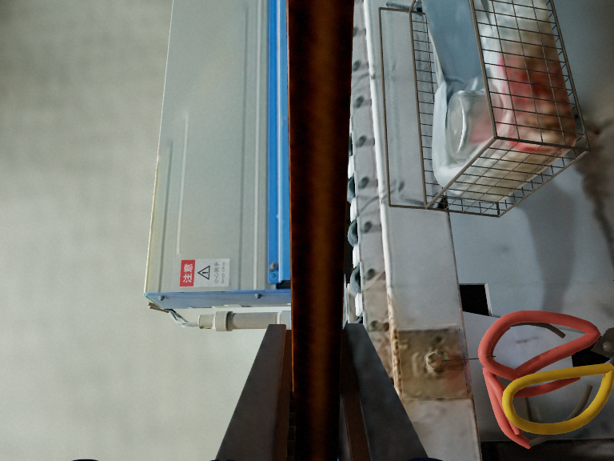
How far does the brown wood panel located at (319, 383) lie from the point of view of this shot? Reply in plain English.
Around 0.090 m.

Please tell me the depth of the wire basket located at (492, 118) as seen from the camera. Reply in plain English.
Somewhere near 0.379 m.

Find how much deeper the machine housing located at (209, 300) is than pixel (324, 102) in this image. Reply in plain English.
0.546 m more distance.

